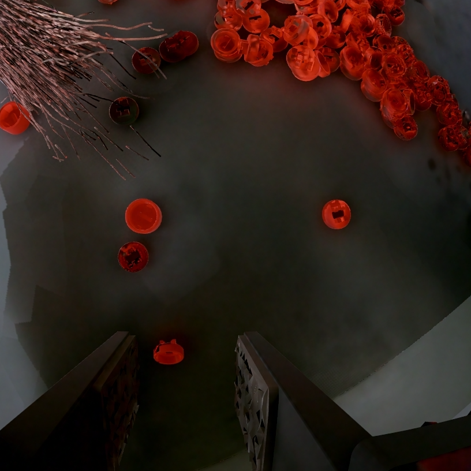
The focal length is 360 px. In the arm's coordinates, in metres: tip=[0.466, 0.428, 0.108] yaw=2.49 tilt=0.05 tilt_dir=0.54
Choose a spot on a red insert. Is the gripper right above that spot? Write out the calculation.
Red insert: pixel (165, 347)
Going straight down, the gripper lands at: (190, 330)
Offset right in the picture ≈ -0.010 m
Offset up in the picture ≈ -0.005 m
Picture right, in the arm's axes = (cos(yaw), sin(yaw)) = (cos(2.49), sin(2.49)) = (-0.795, 0.606)
Picture up, in the arm's axes = (-sin(yaw), cos(yaw)) = (-0.606, -0.795)
Move = offset right * picture right + offset up * picture up = -0.010 * (-0.795, 0.606) + (-0.005) * (-0.606, -0.795) = (0.011, -0.002) m
New position = tip + move = (0.466, 0.428) + (0.011, -0.002) = (0.477, 0.426) m
Distance to move = sqrt(0.011^2 + (-0.002)^2) = 0.011 m
Lined up (within 0.02 m)? 0.011 < 0.02, so yes
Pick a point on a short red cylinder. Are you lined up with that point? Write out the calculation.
Short red cylinder: pixel (134, 247)
Going straight down, the gripper lands at: (190, 330)
Offset right in the picture ≈ -0.024 m
Offset up in the picture ≈ 0.037 m
Picture right, in the arm's axes = (cos(yaw), sin(yaw)) = (cos(2.49), sin(2.49)) = (-0.795, 0.606)
Picture up, in the arm's axes = (-sin(yaw), cos(yaw)) = (-0.606, -0.795)
Move = offset right * picture right + offset up * picture up = -0.024 * (-0.795, 0.606) + 0.037 * (-0.606, -0.795) = (-0.003, -0.044) m
New position = tip + move = (0.466, 0.428) + (-0.003, -0.044) = (0.463, 0.384) m
Distance to move = sqrt((-0.003)^2 + (-0.044)^2) = 0.044 m
Lined up (within 0.02 m)? 0.044 >= 0.02, so no
